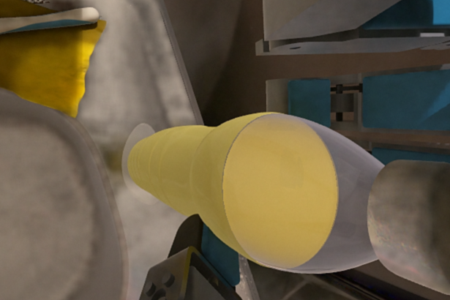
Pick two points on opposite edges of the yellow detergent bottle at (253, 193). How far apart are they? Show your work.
Real span ≈ 5.1 cm
Opposite edges: (249, 259), (259, 112)
Span in pixels = √((259 − 249)² + (259 − 112)²) = 147 px
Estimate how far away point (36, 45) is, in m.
0.25
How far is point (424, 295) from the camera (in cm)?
22.9
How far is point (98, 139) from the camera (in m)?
0.27
